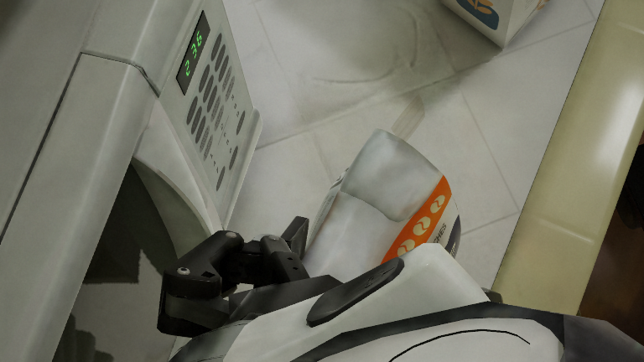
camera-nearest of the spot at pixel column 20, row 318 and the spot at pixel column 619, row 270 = the spot at pixel column 20, row 318
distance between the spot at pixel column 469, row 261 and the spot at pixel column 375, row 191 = 17.2 cm
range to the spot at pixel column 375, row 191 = 50.0 cm
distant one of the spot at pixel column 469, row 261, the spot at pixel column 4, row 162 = the spot at pixel column 469, row 261
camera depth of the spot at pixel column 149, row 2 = 42.9 cm
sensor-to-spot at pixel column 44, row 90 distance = 41.7 cm
